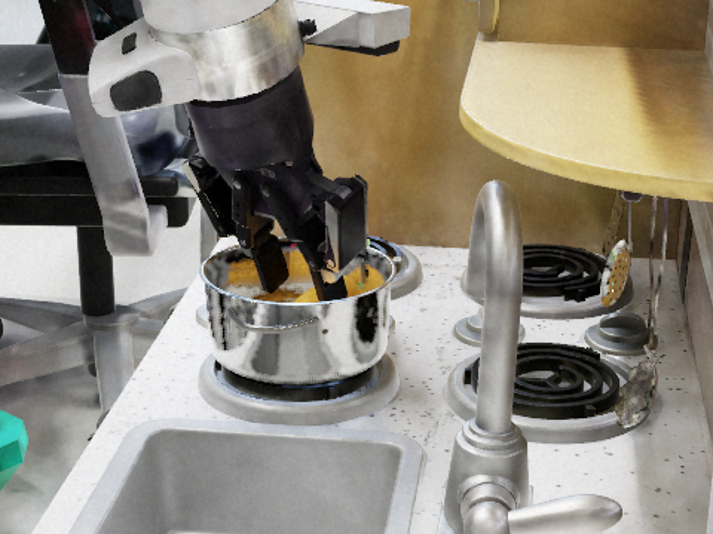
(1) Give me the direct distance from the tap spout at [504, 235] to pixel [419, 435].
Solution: Close to 22.4 centimetres.
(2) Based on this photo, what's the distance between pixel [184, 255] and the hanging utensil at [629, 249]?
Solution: It's about 194.6 centimetres.
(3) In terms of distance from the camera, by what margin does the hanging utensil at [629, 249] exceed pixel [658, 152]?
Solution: 32.2 centimetres behind.
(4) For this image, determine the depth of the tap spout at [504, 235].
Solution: It's roughly 76.7 centimetres from the lens.
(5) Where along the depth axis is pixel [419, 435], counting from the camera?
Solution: I'd say 95.1 centimetres.
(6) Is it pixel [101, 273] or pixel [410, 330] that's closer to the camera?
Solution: Pixel [410, 330] is nearer the lens.
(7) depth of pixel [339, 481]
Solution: About 94.7 centimetres from the camera.
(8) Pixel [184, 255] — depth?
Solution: Approximately 288.0 centimetres.
